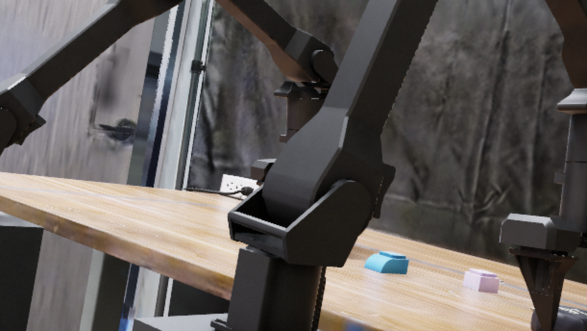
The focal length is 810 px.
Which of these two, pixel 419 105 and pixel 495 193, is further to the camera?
pixel 419 105

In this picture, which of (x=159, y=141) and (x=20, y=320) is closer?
(x=20, y=320)

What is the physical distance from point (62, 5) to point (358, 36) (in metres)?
2.416

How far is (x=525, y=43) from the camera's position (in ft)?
4.743

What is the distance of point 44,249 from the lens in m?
2.920

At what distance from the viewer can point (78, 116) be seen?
2.939 meters

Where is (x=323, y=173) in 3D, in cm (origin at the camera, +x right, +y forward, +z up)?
(2.0, 55.9, -0.6)

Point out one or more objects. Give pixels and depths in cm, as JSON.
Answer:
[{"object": "blue toy building block", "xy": [391, 265], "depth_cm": 103.3}, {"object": "purple toy building block", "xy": [486, 285], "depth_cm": 101.3}]

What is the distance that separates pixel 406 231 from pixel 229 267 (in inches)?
29.67

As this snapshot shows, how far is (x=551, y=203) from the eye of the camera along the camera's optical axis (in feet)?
4.518

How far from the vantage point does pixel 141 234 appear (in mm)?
998

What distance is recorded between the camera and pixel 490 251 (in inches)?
56.70

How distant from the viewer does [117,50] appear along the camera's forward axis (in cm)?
301.6

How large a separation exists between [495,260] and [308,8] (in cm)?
69.9

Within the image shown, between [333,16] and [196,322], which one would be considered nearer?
[196,322]

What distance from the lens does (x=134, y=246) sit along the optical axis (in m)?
0.928

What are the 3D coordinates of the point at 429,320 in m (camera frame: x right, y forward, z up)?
(0.128, 0.760, -0.146)

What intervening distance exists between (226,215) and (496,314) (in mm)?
644
